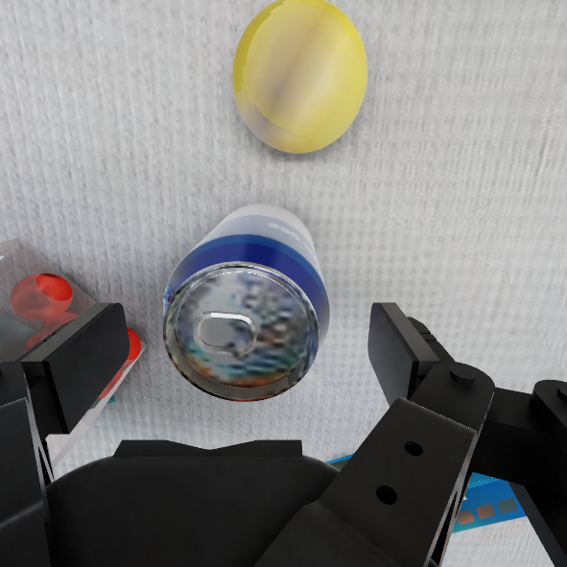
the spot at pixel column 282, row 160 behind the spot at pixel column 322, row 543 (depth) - 16.5 cm
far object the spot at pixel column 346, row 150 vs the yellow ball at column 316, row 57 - the spot at pixel column 346, row 150
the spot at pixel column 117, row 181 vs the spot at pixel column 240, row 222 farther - the spot at pixel column 117, row 181
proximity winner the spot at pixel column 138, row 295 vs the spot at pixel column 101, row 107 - the spot at pixel column 101, row 107
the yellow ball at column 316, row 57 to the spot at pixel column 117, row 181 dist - 13.9 cm
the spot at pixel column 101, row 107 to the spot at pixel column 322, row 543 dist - 22.8 cm
